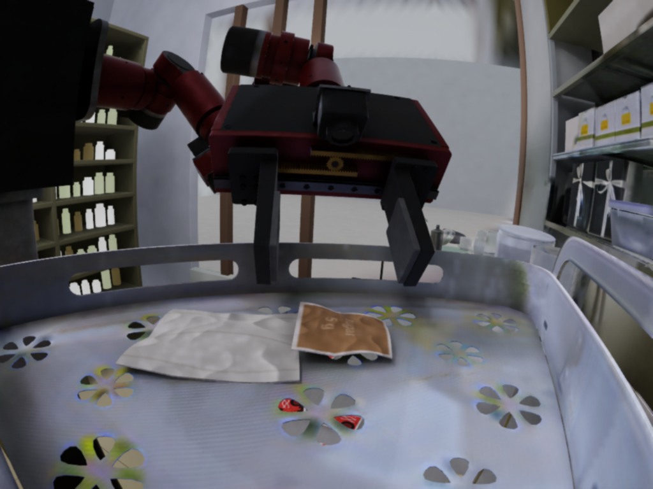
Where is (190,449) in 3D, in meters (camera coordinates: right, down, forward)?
(-0.037, 0.056, 0.071)

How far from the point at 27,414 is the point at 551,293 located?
23.6 cm

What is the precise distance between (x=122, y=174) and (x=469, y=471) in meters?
2.045

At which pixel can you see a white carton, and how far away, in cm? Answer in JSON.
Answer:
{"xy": [586, 133], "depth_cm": 79.7}

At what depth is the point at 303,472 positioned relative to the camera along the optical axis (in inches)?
2.73

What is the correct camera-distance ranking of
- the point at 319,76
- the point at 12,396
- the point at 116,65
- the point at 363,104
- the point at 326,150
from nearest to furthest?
the point at 12,396 → the point at 363,104 → the point at 326,150 → the point at 319,76 → the point at 116,65

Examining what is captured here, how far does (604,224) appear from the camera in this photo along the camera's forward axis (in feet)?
2.342

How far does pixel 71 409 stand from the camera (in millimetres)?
71

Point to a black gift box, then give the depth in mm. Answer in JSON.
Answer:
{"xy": [583, 188], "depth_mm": 860}

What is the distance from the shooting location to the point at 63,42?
31.2cm

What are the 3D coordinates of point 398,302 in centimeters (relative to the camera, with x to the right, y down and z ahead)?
(4.4, 3.5, 19.4)

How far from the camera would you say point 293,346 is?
0.394 feet

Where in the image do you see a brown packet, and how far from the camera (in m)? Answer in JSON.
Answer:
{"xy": [370, 334], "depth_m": 0.141}

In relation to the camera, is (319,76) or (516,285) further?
(319,76)

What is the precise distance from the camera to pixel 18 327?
10.4 cm

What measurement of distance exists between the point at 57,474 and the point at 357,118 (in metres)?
0.183

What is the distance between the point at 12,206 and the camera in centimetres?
31.0

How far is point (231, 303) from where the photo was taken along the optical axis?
17.3 cm

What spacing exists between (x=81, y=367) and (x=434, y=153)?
0.214 metres

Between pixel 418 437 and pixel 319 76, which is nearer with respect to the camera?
pixel 418 437
